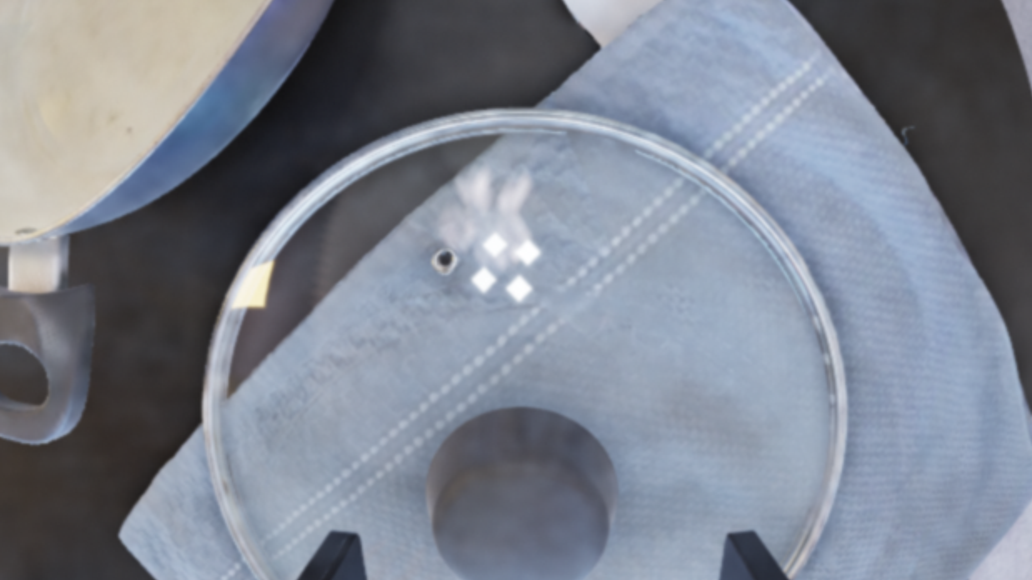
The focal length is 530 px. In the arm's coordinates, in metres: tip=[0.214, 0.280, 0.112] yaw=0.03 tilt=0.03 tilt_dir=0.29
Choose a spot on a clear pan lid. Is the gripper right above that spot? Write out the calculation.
Clear pan lid: at (500, 290)
Spot straight below the gripper: (541, 519)
Gap right in the picture ≈ -0.012 m
Gap up in the picture ≈ 0.062 m
Picture right, in the arm's axes = (cos(yaw), sin(yaw)) = (cos(0.03), sin(0.03)) = (1.000, 0.030)
Picture up, in the arm's axes = (-sin(yaw), cos(yaw)) = (-0.030, 1.000)
Move = gap right * picture right + gap up * picture up = -0.012 * (1.000, 0.030) + 0.062 * (-0.030, 1.000) = (-0.014, 0.062) m
Target = tip + move = (0.214, 0.280) + (-0.014, 0.062) = (0.200, 0.342) m
Distance to move = sqrt((-0.014)^2 + 0.062^2) = 0.064 m
Lined up (within 0.02 m)? 0.064 >= 0.02, so no
